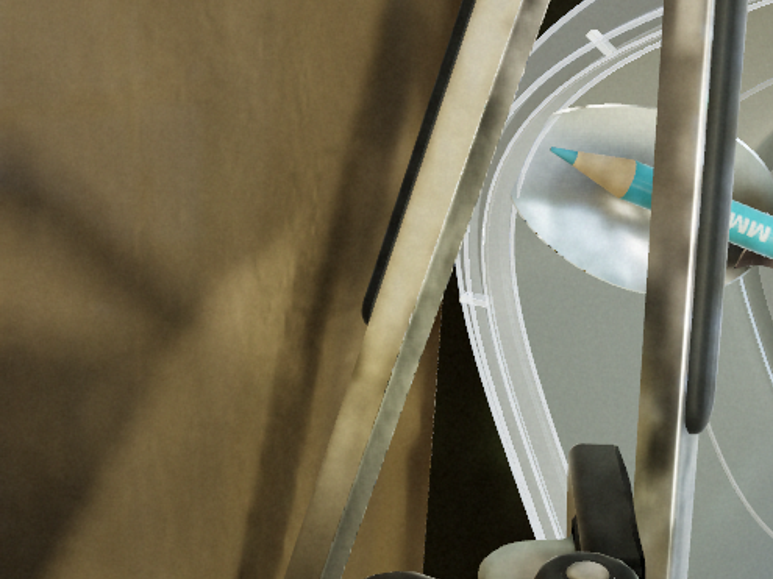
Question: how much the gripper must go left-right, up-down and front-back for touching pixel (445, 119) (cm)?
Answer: 3.8 cm left, 5.4 cm up and 2.8 cm forward

